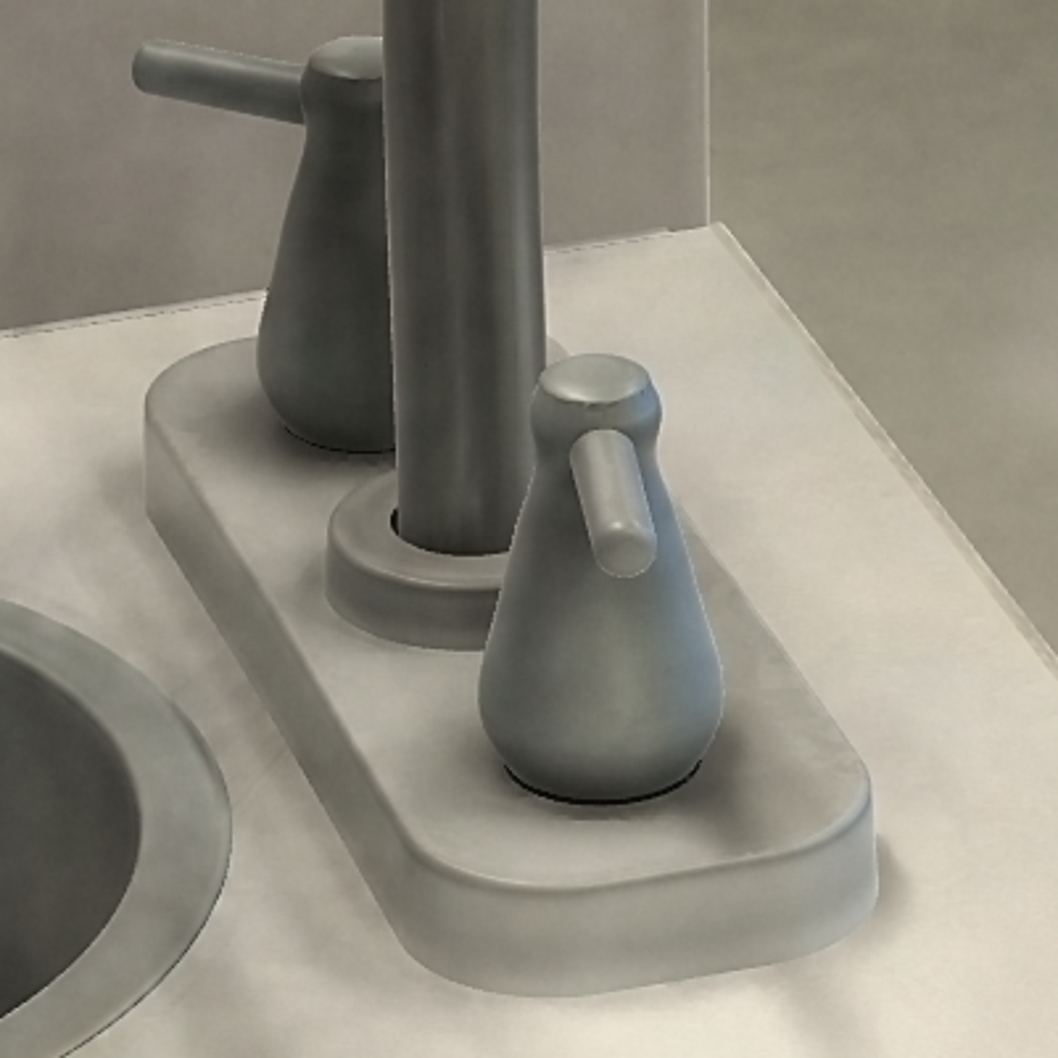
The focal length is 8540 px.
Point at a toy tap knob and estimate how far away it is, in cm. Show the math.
Pixel: (621, 729)
Endpoints: (533, 395), (626, 804)
Span in pixels = sqrt((626 - 533)**2 + (804 - 395)**2) = 419 px
Actual span ~ 5.1 cm
Depth = focal length * actual span / span in pixels = 8540 * 5.1 / 419 = 103.9 cm
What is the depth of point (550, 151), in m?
1.188
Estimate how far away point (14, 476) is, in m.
1.141
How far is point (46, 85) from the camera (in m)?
1.165
